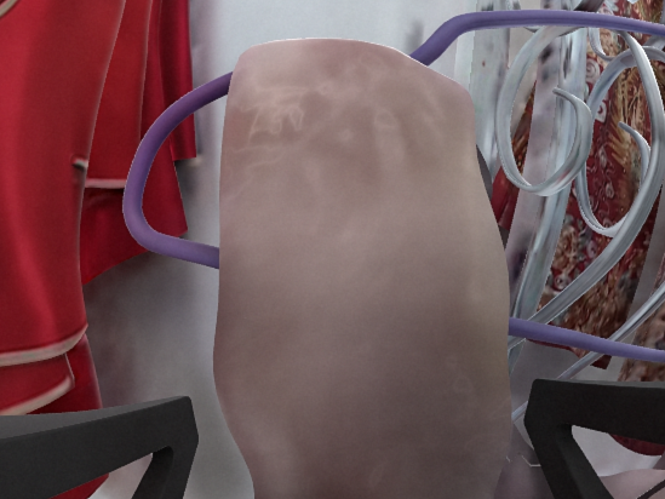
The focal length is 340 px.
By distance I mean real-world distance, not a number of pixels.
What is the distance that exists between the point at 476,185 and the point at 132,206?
0.081 m

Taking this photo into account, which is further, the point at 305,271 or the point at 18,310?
the point at 18,310

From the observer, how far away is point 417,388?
59 millimetres

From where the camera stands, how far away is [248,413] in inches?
2.76

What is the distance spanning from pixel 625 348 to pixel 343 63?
0.418 ft

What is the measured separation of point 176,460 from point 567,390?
3.55 inches

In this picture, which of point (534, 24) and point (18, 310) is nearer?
point (534, 24)

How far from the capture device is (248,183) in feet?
0.227

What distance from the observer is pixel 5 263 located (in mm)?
131

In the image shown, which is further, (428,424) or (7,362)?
(7,362)

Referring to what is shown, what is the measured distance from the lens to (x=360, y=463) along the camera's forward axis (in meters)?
0.060

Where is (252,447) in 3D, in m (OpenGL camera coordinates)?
(-0.019, -0.046, -0.068)

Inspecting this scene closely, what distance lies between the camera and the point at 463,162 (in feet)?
0.204

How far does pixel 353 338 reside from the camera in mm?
64

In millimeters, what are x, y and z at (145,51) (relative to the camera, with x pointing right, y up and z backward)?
(-182, 201, -260)

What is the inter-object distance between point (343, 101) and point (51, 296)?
8.47 inches

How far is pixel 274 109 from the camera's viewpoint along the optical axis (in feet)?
0.221

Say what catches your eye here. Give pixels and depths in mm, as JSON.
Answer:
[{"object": "purple hanger", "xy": [429, 55], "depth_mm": 73}]
